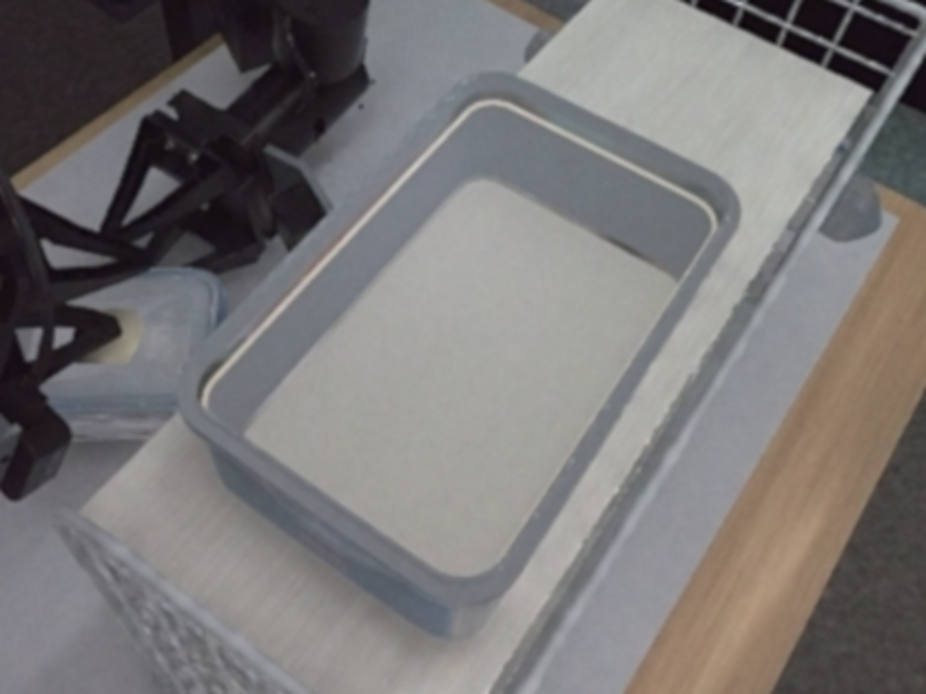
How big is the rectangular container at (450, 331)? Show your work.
Physical span ≈ 19.7 cm
Opposite edges: (299, 544), (601, 117)
Span in the image = √((601 - 299)² + (544 - 117)²) = 523 px
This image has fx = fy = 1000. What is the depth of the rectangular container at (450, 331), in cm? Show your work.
Depth = focal length × physical span / span in the image = 1000 × 19.7 / 523 = 37.7 cm
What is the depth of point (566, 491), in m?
0.300
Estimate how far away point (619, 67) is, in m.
0.501
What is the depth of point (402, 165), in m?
0.387
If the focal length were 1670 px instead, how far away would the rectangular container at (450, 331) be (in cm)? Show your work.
Depth = focal length × physical span / span in the image = 1670 × 19.7 / 523 = 62.9 cm
